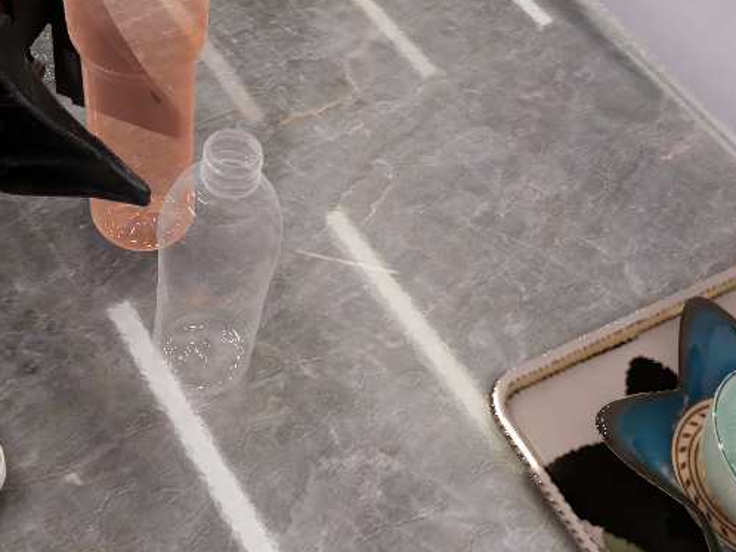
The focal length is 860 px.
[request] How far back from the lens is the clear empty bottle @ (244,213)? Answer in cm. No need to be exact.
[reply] 38 centimetres.
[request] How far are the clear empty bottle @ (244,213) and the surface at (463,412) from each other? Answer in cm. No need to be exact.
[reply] 21 centimetres.
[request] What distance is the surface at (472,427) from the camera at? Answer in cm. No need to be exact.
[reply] 52 centimetres.
